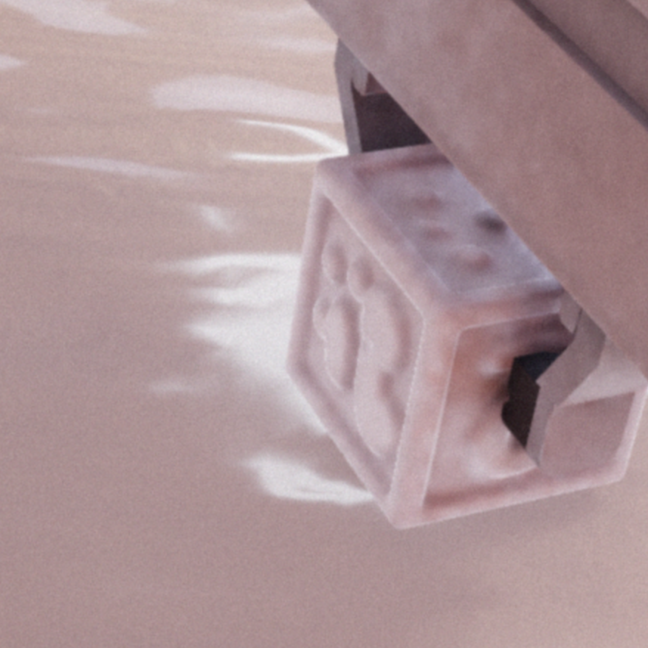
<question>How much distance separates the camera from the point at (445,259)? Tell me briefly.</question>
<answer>Around 0.393 metres.</answer>
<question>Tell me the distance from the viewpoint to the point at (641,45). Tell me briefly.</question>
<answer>It's about 0.328 metres away.</answer>
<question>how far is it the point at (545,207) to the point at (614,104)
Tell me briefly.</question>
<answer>I get 0.028 metres.</answer>
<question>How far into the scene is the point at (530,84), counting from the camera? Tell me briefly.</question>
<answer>It's 0.354 metres away.</answer>
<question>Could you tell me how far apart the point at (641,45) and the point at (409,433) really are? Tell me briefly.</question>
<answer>Close to 0.096 metres.</answer>
